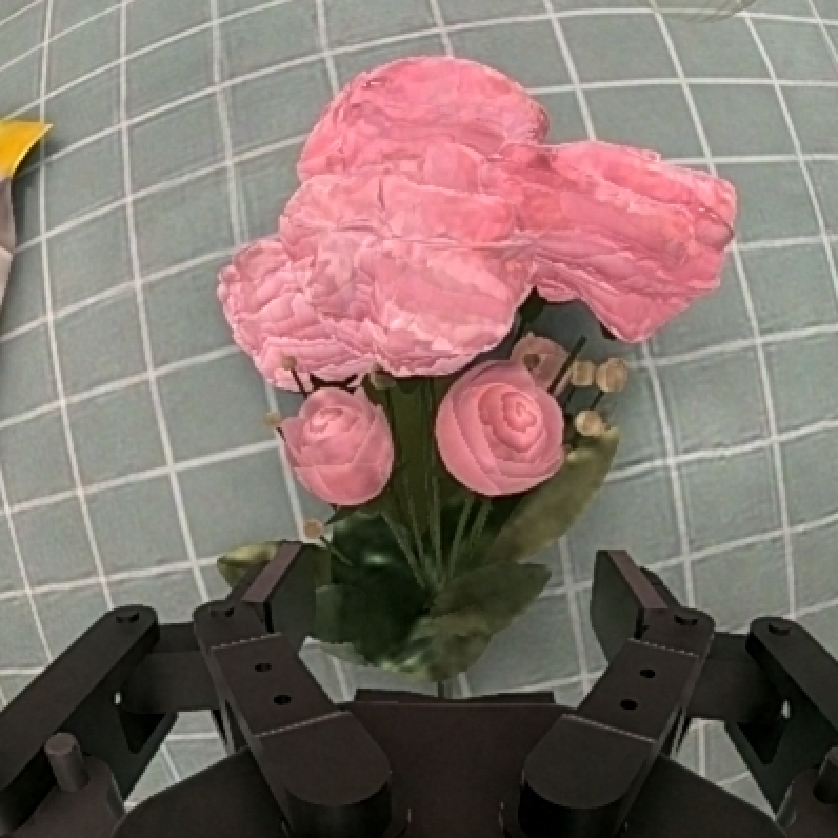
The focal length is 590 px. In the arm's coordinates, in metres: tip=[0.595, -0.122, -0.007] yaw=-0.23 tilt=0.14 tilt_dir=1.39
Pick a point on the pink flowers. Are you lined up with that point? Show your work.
Pink flowers: at (434, 535)
Going straight down, the gripper lands at: (454, 559)
Gap right in the picture ≈ -0.006 m
Gap up in the picture ≈ 0.007 m
Picture right, in the arm's axes = (cos(yaw), sin(yaw)) = (cos(-0.23), sin(-0.23)) = (0.974, -0.228)
Picture up, in the arm's axes = (-sin(yaw), cos(yaw)) = (0.228, 0.974)
Move = gap right × picture right + gap up × picture up = -0.006 × (0.974, -0.228) + 0.007 × (0.228, 0.974) = (-0.004, 0.008) m
Goal = tip + move = (0.595, -0.122) + (-0.004, 0.008) = (0.591, -0.114) m
Distance to move = √((-0.004)² + 0.008²) = 0.009 m
Lined up (within 0.02 m)? 0.009 < 0.02, so yes
